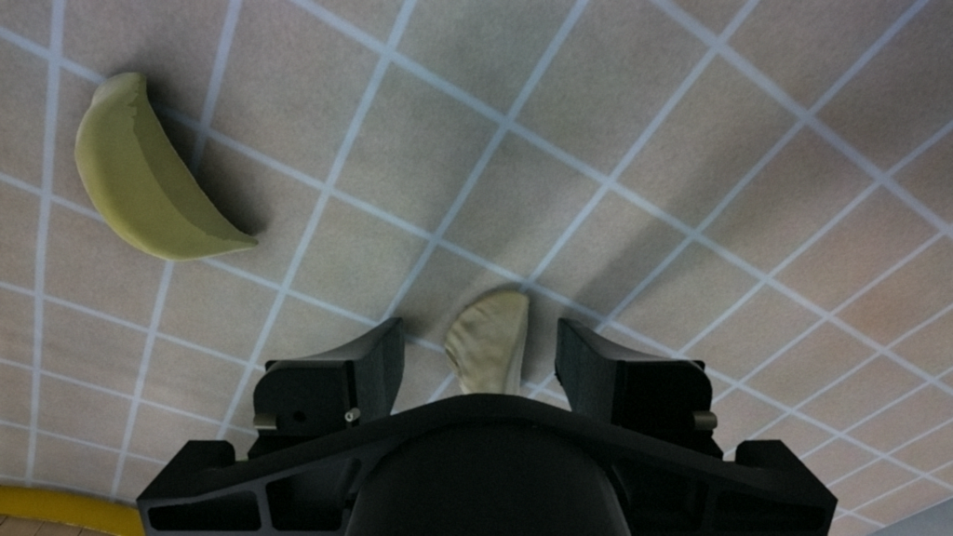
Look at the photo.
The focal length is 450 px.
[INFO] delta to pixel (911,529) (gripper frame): Right 26.6 cm / down 15.4 cm / forward 5.1 cm.
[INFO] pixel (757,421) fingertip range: 14.9 cm.
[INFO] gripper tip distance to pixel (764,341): 12.0 cm.
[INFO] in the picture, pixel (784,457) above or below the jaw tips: Below.
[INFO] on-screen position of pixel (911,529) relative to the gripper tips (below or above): Below.
